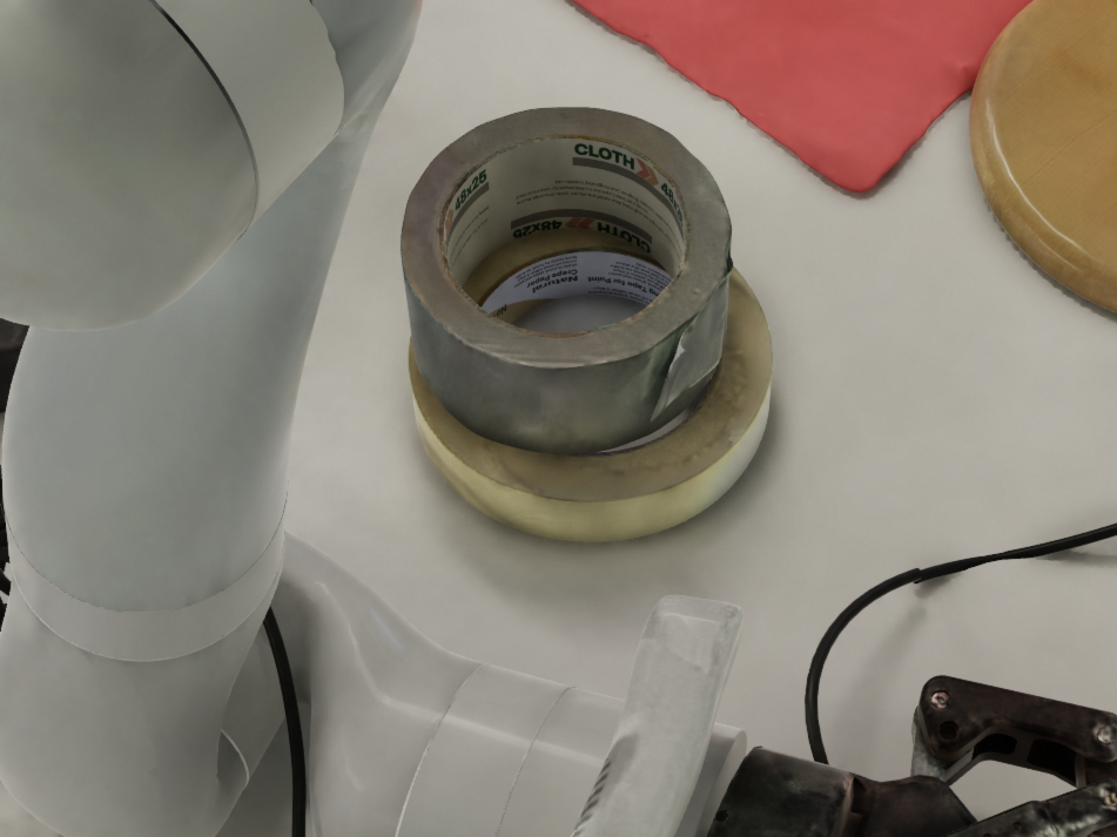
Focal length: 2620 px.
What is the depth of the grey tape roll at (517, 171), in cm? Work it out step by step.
Physical size: about 11.3 cm
Edges: (566, 106), (566, 454)
Size in pixels = 454 - 106 = 348 px
Distance = focal length * physical size / size in pixels = 2620 * 11.3 / 348 = 85.1 cm
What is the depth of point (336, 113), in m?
0.496
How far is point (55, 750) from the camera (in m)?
0.706
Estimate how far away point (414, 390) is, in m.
0.834
